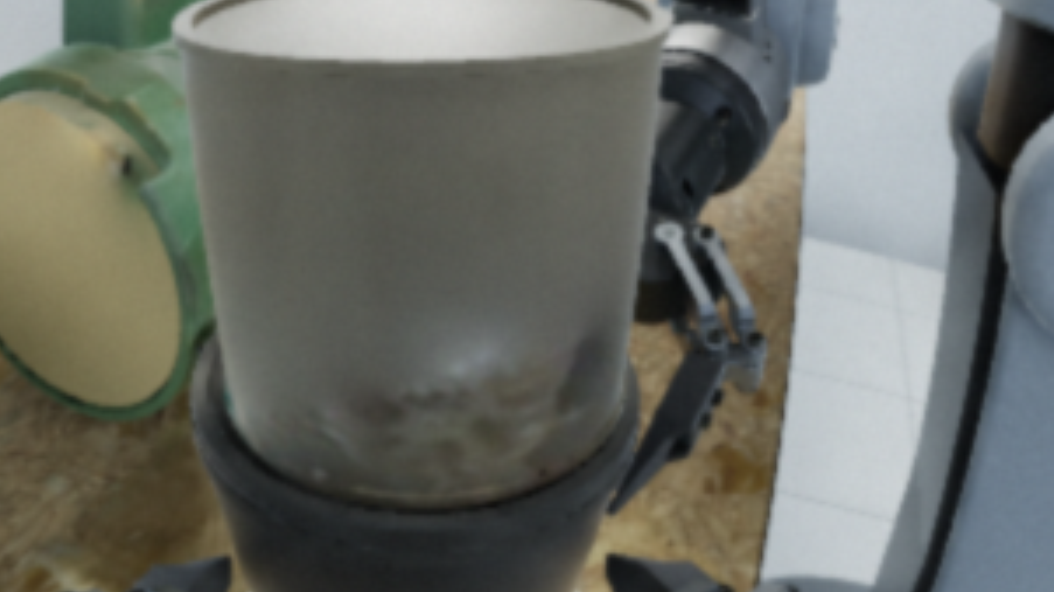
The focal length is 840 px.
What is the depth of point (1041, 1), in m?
0.350
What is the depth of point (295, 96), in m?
0.134
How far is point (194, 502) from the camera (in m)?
0.337
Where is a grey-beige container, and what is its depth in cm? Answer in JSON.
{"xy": [432, 162], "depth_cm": 13.6}
